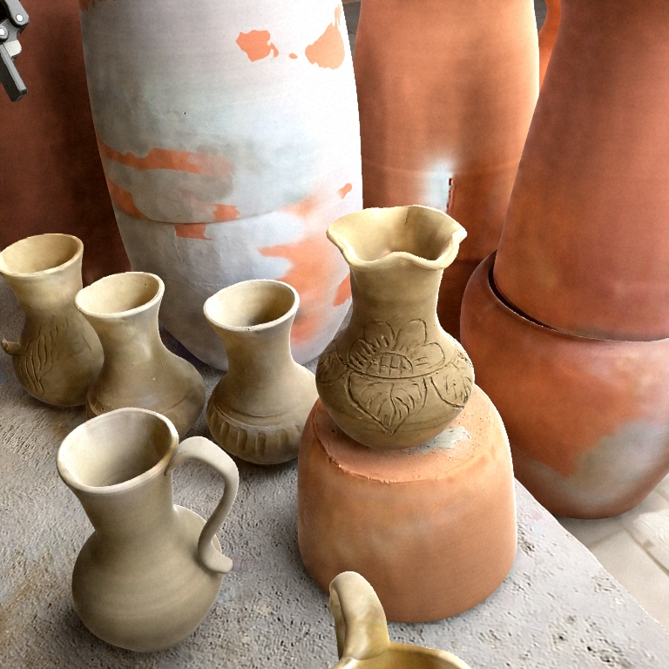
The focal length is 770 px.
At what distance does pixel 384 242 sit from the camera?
78.8cm

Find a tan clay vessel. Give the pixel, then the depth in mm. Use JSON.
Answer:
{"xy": [125, 597], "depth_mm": 777}

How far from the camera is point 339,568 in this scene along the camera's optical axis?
0.85 m

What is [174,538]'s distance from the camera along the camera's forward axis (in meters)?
0.80

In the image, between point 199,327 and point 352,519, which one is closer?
point 352,519

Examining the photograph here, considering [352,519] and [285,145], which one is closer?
[352,519]

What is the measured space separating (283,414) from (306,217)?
0.27m

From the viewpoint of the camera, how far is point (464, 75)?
1.15 meters

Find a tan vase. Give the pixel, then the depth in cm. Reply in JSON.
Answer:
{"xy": [252, 319], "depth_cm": 105.9}

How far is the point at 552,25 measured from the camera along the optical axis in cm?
138.2

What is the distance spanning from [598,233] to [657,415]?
26.6 cm

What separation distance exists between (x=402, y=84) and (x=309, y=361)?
459 mm

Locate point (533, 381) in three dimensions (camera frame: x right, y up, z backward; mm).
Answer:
(274, -64, -1065)

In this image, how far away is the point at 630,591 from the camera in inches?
44.74

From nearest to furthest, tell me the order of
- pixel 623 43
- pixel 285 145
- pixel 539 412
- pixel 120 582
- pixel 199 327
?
pixel 120 582, pixel 623 43, pixel 285 145, pixel 539 412, pixel 199 327

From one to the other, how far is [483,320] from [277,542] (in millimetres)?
431

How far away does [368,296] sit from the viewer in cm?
73.6

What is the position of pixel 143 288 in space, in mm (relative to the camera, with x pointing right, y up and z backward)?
(-265, 63, -1074)

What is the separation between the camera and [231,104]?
95.2 centimetres
